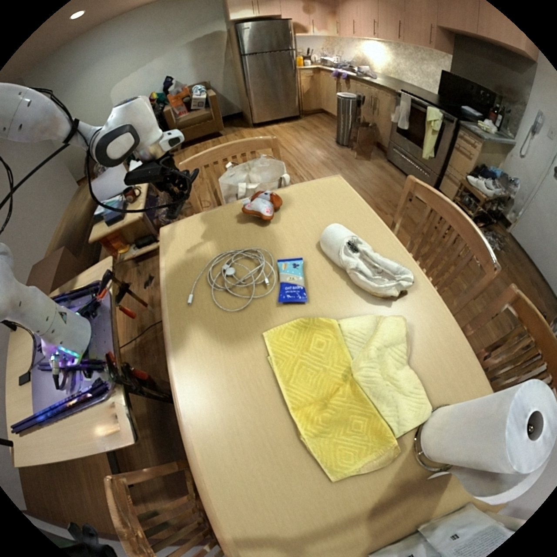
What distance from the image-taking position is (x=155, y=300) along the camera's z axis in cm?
156.2

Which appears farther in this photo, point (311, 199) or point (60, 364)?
point (311, 199)

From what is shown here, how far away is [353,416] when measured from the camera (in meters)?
0.424

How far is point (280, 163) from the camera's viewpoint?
0.973m

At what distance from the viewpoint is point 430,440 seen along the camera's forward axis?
0.336m

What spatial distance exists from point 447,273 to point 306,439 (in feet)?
5.373

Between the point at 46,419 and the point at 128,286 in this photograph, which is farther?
the point at 128,286

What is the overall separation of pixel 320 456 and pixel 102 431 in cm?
56.1

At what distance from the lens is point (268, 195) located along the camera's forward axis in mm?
768

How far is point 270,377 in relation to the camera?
19.91 inches

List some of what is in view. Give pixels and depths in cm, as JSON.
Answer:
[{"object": "white paper towel roll", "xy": [470, 431], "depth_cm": 22.6}, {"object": "white cap", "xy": [357, 256], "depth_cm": 60.7}, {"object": "wooden chair", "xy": [445, 208], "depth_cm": 64.6}, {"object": "yellow cloth", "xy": [317, 372], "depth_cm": 49.1}]

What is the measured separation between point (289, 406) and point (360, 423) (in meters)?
0.156

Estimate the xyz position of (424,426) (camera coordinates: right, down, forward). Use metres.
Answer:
(0.319, 0.323, 0.383)

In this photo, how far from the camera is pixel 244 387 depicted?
0.496 metres

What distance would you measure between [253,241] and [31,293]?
0.660 meters

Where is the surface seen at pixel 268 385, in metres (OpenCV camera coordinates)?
(-0.022, 0.238, 0.495)

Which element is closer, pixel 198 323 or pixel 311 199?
pixel 198 323

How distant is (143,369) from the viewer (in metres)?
1.281
